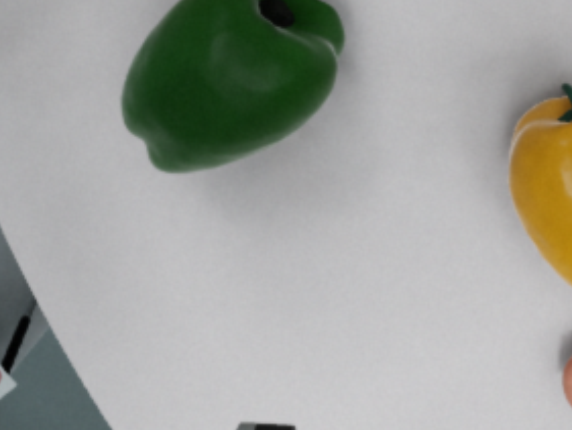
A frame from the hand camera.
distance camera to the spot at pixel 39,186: 36.6 cm
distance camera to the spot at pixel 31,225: 37.9 cm
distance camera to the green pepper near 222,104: 22.5 cm
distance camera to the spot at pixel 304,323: 36.5 cm
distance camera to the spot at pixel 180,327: 38.7 cm
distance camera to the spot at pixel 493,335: 34.1 cm
